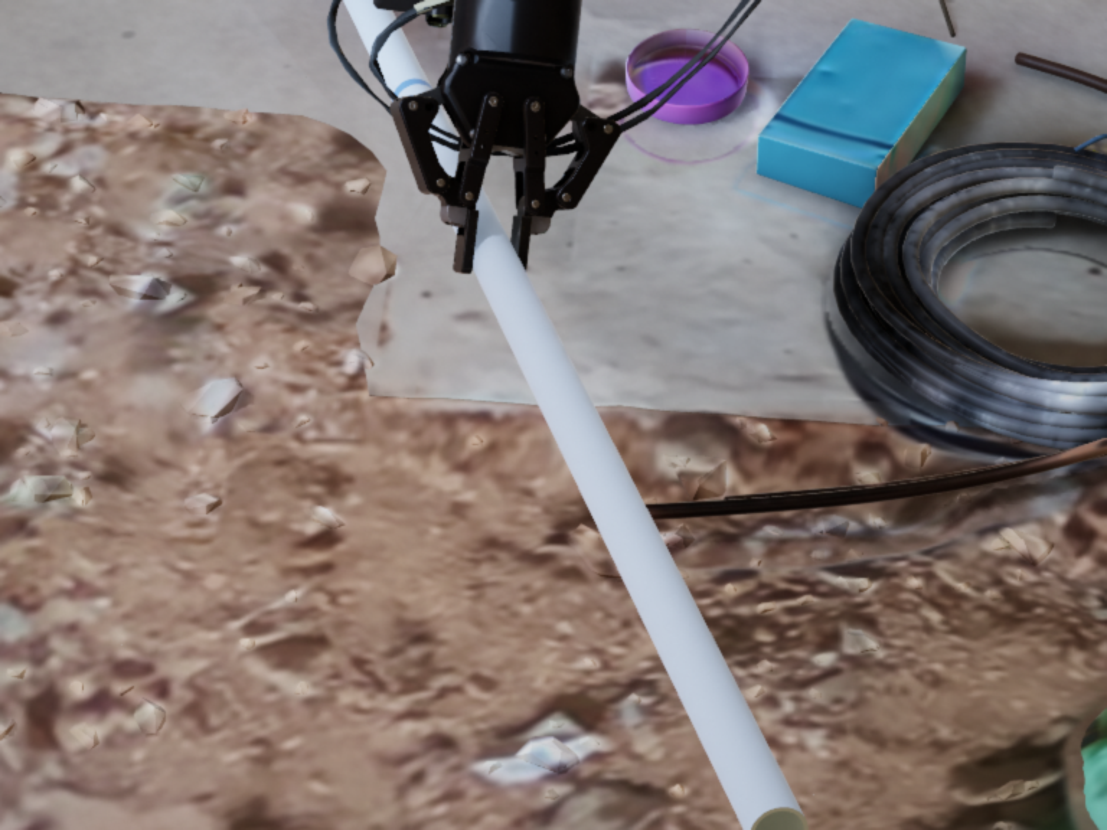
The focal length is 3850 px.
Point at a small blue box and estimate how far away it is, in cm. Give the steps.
Pixel: (856, 117)
Opposite edges: (810, 69), (915, 154)
Apparent size = sqrt((915 - 810)**2 + (154 - 69)**2) = 135 px
Physical size ~ 9.6 cm
Distance = focal length * physical size / apparent size = 3850 * 9.6 / 135 = 273.8 cm
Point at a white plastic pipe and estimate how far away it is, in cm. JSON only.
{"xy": [691, 672], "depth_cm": 181.3}
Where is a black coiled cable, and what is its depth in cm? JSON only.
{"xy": [924, 209], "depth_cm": 256.0}
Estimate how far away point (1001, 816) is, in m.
2.12
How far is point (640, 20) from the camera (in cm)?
277.1
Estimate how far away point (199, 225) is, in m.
2.58
